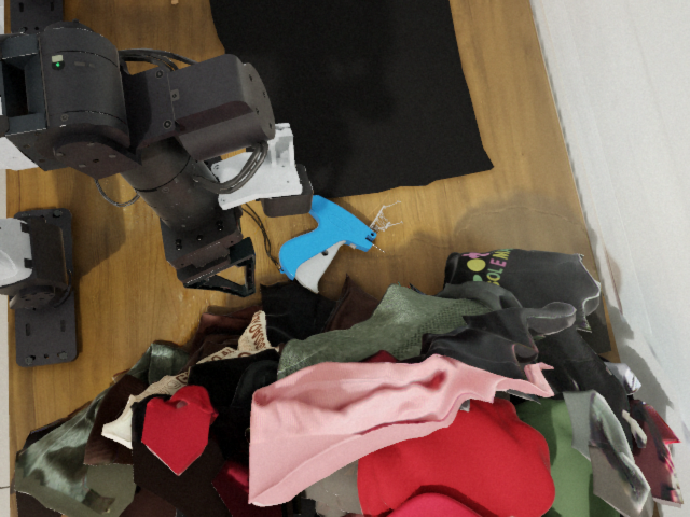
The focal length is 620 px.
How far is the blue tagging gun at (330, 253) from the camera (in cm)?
87.2
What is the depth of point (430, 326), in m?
0.652
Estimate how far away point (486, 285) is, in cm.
71.3
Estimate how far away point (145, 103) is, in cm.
42.3
